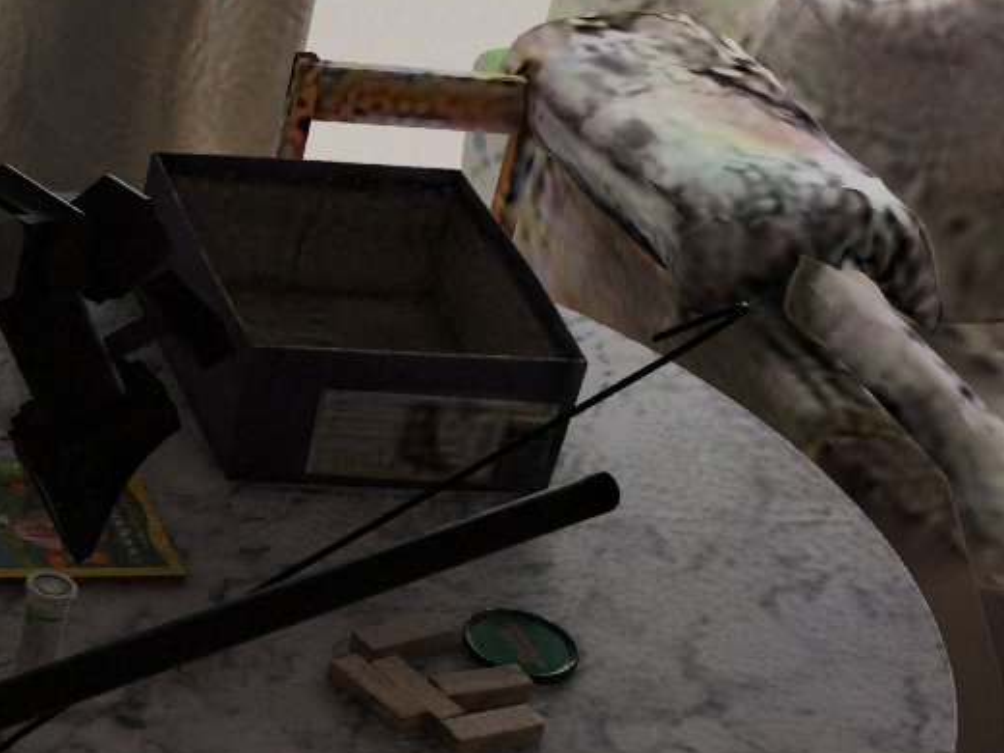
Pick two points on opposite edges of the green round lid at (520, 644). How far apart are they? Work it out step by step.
Real span ~ 8.6 cm
Endpoints: (463, 626), (577, 662)
Span in pixels = sqrt((577 - 463)**2 + (662 - 626)**2) = 120 px
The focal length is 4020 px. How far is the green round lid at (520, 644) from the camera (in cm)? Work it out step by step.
Depth = focal length * real span / span in pixels = 4020 * 8.6 / 120 = 288.1 cm
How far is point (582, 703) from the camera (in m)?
2.86
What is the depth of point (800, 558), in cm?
310.6
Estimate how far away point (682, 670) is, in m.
2.93
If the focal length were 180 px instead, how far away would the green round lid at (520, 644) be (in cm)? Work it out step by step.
Depth = focal length * real span / span in pixels = 180 * 8.6 / 120 = 12.9 cm
